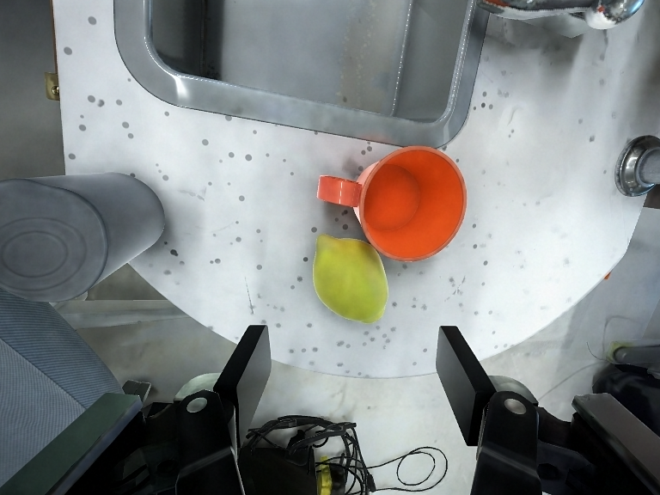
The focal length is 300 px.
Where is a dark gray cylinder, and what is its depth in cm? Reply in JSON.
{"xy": [116, 214], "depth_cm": 11.6}
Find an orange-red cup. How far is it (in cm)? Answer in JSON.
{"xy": [424, 188], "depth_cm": 18.4}
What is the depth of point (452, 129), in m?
0.189
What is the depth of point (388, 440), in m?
1.003
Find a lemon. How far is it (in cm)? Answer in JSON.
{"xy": [351, 277], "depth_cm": 15.9}
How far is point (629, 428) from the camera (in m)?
0.069
